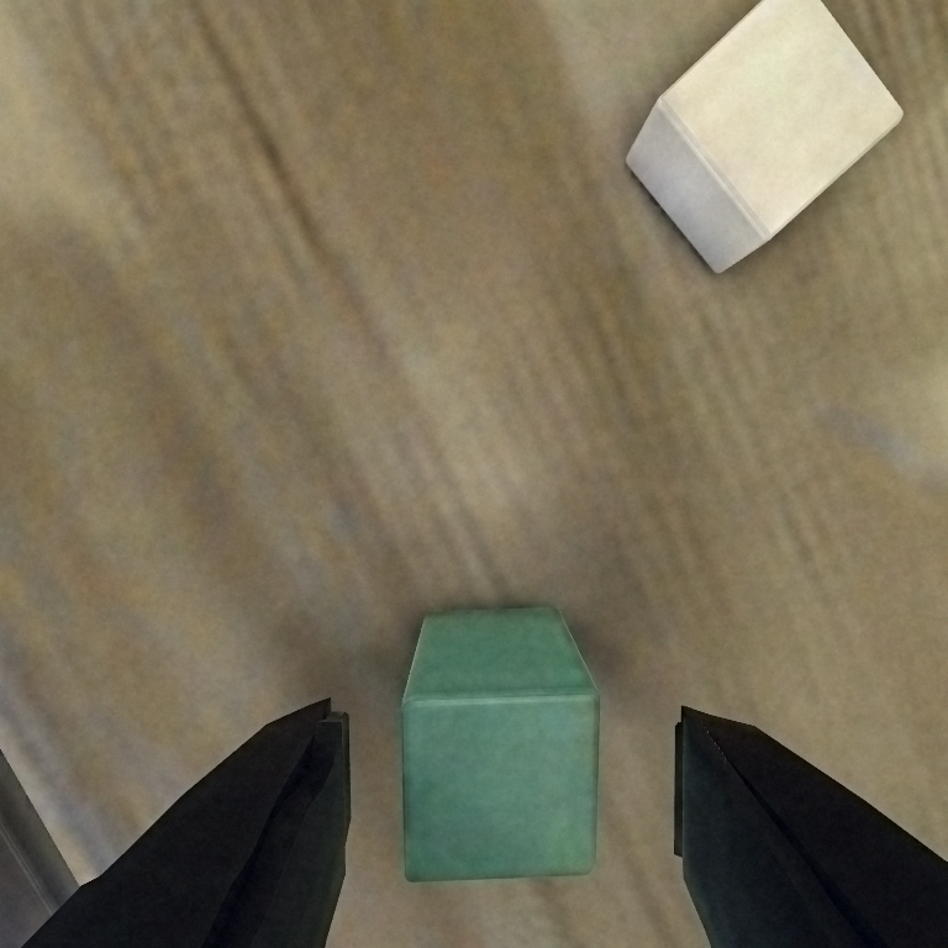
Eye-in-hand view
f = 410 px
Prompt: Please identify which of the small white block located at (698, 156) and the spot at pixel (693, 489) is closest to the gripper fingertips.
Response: spot at pixel (693, 489)

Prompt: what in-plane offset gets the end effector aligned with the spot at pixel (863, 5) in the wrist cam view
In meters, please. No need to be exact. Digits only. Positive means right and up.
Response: (+0.07, +0.14)

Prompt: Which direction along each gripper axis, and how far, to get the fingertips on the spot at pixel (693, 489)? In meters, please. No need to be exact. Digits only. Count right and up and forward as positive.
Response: (+0.04, +0.04, +0.03)

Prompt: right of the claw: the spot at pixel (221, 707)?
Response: no

